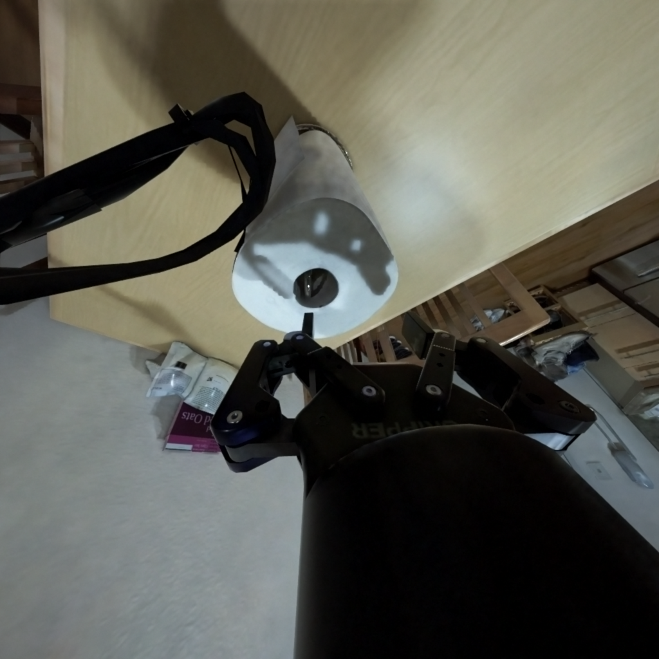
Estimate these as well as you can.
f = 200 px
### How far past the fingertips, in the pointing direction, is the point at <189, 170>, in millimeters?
272 millimetres.

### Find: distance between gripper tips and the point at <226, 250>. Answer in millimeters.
408 millimetres.

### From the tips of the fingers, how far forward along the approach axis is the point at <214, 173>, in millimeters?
274 millimetres.

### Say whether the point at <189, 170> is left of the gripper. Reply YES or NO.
YES.

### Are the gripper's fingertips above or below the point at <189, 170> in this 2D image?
Below.

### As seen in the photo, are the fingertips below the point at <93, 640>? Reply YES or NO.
NO.

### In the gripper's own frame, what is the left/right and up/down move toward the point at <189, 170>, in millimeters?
Left by 250 millimetres, then up by 148 millimetres.

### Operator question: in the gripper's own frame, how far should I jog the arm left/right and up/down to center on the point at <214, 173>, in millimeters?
Left by 210 millimetres, then up by 144 millimetres.

